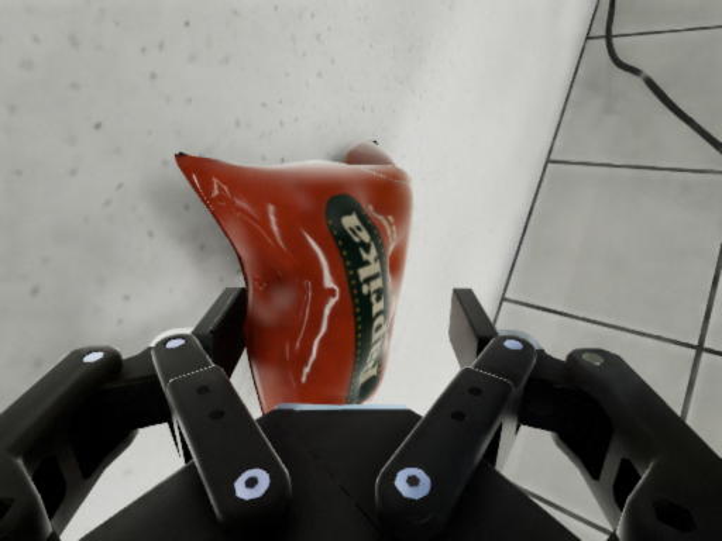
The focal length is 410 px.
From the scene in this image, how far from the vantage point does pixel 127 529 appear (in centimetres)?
6.5

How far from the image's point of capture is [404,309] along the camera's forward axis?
0.318 metres

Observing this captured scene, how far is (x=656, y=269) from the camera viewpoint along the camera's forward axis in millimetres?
458

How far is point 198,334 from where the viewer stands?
0.119 metres

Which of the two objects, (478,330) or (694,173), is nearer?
(478,330)

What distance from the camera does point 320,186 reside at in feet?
0.435

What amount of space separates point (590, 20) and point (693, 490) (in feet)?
2.350

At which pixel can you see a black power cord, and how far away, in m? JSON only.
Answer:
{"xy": [717, 145], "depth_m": 0.405}

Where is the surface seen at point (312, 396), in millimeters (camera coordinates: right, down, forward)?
(-16, 41, 133)

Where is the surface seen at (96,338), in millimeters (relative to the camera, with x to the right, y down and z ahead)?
(-89, 23, 139)

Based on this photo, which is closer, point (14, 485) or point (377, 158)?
point (14, 485)

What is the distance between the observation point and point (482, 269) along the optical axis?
1.472 feet

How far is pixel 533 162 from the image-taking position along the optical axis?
0.519m

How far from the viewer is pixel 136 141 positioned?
5.36 inches

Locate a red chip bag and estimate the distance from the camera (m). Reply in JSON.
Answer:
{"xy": [309, 219], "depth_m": 0.125}

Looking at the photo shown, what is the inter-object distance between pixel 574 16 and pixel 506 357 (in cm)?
59.4

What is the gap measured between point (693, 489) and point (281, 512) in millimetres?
68

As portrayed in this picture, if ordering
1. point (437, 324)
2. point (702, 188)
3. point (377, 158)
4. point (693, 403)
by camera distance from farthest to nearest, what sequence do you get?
1. point (702, 188)
2. point (693, 403)
3. point (437, 324)
4. point (377, 158)

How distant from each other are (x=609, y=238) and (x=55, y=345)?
537 millimetres
